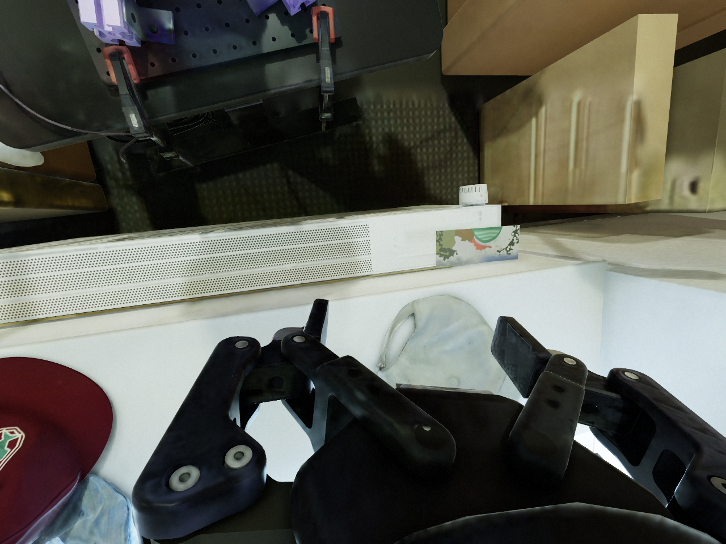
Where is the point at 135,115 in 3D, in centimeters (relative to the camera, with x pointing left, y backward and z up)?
(26.5, -36.4, 18.3)

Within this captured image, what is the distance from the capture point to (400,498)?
0.062 metres

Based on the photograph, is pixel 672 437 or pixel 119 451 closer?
pixel 672 437

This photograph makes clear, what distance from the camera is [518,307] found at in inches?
20.93

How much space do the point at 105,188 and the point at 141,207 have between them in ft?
0.382

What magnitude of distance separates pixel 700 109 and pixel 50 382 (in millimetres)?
1271

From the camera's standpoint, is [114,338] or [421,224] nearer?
[114,338]

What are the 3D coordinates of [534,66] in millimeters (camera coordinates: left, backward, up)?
(-627, -1141, 754)

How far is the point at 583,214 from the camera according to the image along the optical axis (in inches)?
56.84

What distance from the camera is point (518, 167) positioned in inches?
42.30

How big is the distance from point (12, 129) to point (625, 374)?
61.6 centimetres

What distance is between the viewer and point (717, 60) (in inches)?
25.29

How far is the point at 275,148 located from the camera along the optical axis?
1123mm

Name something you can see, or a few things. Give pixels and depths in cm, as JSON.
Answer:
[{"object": "light tan box", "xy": [586, 136], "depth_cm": 80.8}, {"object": "picture card", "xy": [505, 248], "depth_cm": 69.2}, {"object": "white dial", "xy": [467, 196], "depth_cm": 68.0}]

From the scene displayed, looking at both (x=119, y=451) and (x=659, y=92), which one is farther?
(x=659, y=92)

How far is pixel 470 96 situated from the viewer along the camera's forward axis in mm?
1233

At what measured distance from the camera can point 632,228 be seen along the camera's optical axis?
1.009 metres

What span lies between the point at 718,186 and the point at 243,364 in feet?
3.383
